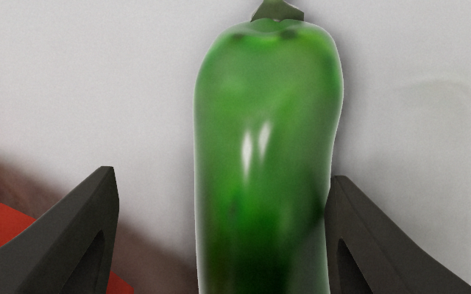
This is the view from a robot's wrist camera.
* **jaw tip to pixel (7, 53) distance:** 4 inches
* **lateral move to align with pixel (142, 124):** 1 inch left
* **distance, fingertips to pixel (272, 105):** 1 inch
